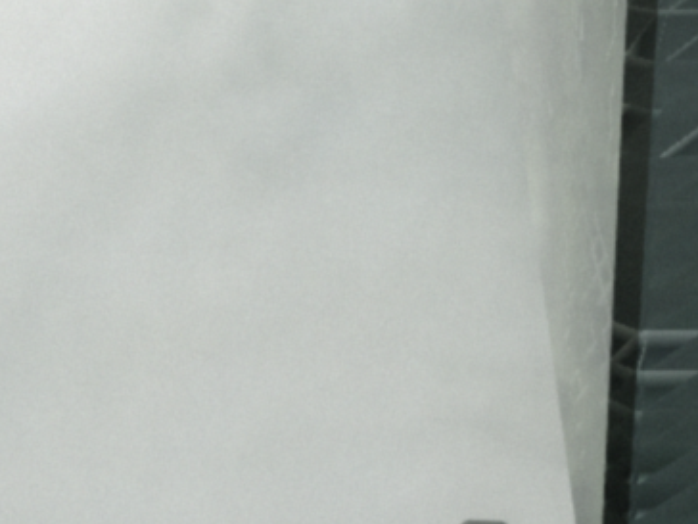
[request] Which object has the greater depth, the surface at (108,164) or the surface at (511,488)?
[reply] The surface at (108,164), by depth.
[request] How far into the scene is the surface at (75,521), counting from the camera? Answer in inches.
[reply] It's roughly 7.0 inches from the lens.
[request] What's the depth of the surface at (560,22) in this frame? Answer in inches.
[reply] It's roughly 3.4 inches from the lens.
[request] Are the camera and the surface at (75,519) separated by more than 3 inches? Reply YES or NO.
[reply] YES
[request] please estimate depth for the surface at (206,104)
Answer in inches.
[reply] The depth is 9.9 inches.
[request] What's the distance from my viewpoint to the surface at (313,513)? Answer in inches.
[reply] Depth: 6.9 inches.
